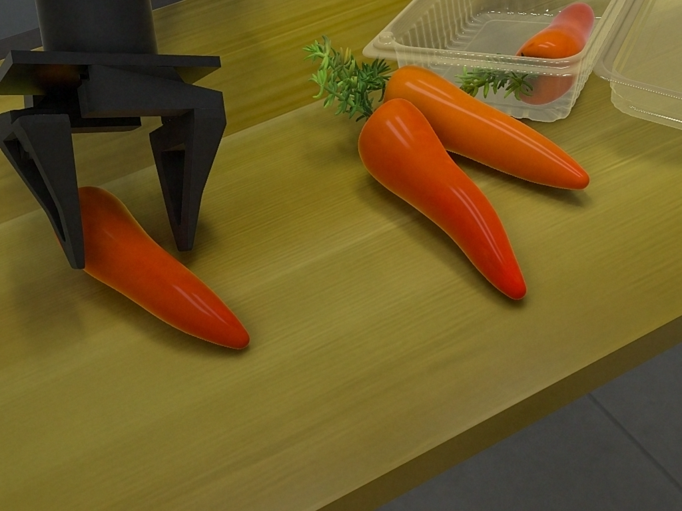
farther one between pixel (254, 110) and pixel (511, 142) = pixel (254, 110)
farther one between pixel (359, 454) and the red-orange carrot near (402, 156) = red-orange carrot near (402, 156)
farther one between pixel (475, 233) and pixel (576, 191) = pixel (576, 191)
farther one between pixel (488, 349) and pixel (281, 50) = pixel (281, 50)
